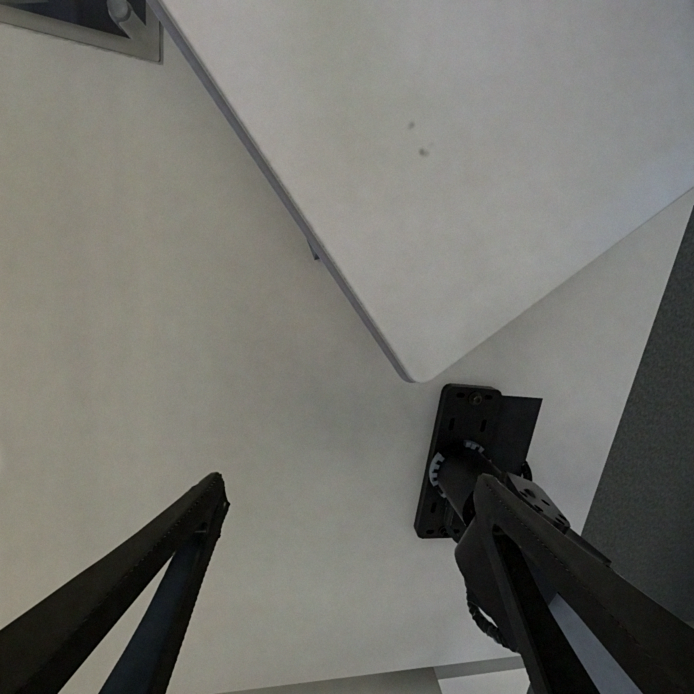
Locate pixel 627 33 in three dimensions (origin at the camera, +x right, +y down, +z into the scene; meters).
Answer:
(0.138, -0.154, 0.123)

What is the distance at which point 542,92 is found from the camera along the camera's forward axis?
0.122 metres

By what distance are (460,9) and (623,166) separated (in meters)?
0.116

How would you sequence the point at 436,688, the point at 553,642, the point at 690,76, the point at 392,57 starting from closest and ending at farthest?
the point at 553,642
the point at 392,57
the point at 690,76
the point at 436,688

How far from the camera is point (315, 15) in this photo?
10.4 cm

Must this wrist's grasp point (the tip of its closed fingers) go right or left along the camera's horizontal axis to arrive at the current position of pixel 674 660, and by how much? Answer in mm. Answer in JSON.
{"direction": "right", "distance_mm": 50}

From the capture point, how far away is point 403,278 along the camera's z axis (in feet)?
0.426

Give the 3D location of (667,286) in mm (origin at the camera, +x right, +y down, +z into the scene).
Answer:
(1546, -292, 1202)

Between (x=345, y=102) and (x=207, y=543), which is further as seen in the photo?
(x=345, y=102)

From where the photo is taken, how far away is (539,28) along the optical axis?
0.117m

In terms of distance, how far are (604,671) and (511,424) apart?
0.682 ft

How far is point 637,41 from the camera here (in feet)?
0.408

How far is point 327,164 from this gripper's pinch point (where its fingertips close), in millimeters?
137

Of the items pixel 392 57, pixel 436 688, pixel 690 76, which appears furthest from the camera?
pixel 436 688

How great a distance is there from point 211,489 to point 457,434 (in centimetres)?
27.3

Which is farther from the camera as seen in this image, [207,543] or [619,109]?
[619,109]

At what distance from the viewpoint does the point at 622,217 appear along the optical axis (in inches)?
5.57

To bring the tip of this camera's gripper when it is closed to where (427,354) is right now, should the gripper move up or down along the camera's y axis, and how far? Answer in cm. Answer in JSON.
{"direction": "up", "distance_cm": 4.7}

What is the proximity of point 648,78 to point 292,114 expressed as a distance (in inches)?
7.25

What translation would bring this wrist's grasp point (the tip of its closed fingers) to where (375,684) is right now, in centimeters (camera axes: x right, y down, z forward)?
(3.8, 42.1, 25.8)

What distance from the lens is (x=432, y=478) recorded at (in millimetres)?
287

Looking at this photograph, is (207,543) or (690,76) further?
(690,76)

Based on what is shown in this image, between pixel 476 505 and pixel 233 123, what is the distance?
0.186 meters

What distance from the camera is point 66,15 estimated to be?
0.815 ft

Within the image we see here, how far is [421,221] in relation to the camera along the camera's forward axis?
0.126 metres

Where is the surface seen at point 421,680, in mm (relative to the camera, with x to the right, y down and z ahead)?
(107, 478, 358)

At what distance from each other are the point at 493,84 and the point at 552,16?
1.56 inches
